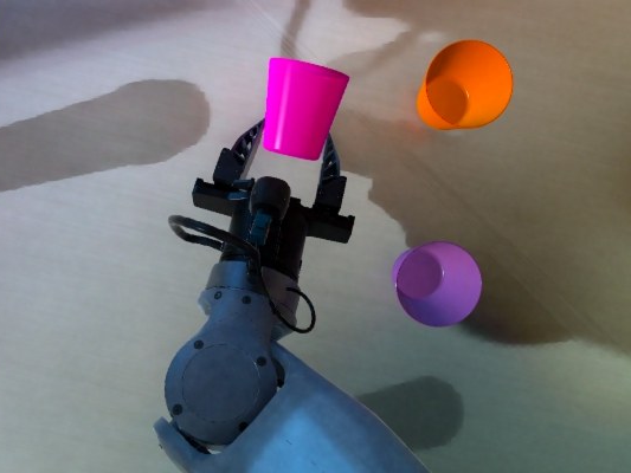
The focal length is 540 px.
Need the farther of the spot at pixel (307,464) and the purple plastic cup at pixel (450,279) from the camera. the purple plastic cup at pixel (450,279)
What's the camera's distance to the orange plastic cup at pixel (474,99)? approx. 55.1 centimetres
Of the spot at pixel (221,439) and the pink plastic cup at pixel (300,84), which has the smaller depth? the spot at pixel (221,439)
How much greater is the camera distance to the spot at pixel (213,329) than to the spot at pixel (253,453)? approx. 5.8 centimetres
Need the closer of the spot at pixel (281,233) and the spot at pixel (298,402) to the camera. the spot at pixel (298,402)
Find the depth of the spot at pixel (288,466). approx. 31.2 centimetres
